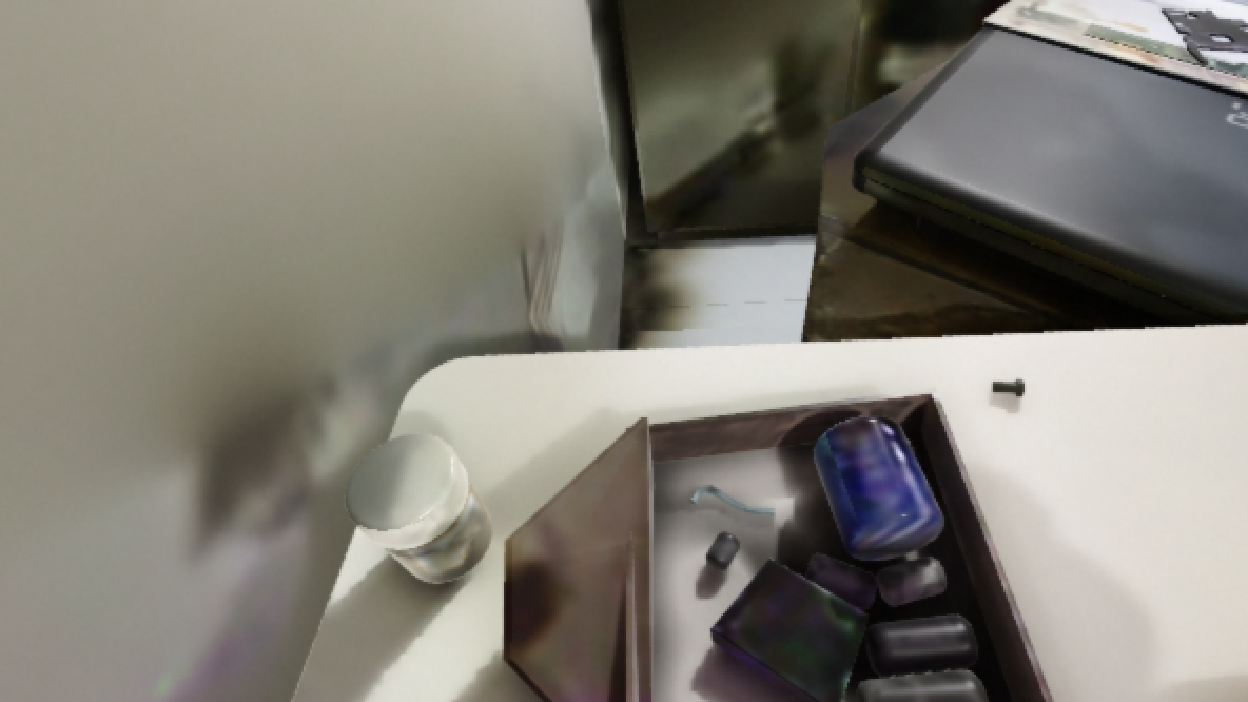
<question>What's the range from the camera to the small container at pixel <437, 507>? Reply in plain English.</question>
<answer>Approximately 13 cm.</answer>
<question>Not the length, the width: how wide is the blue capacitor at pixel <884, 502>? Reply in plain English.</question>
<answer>About 2 cm.</answer>
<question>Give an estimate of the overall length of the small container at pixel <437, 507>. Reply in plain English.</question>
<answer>I'd guess 4 cm.</answer>
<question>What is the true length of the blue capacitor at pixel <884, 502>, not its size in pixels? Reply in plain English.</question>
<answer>It's 3 cm long.</answer>
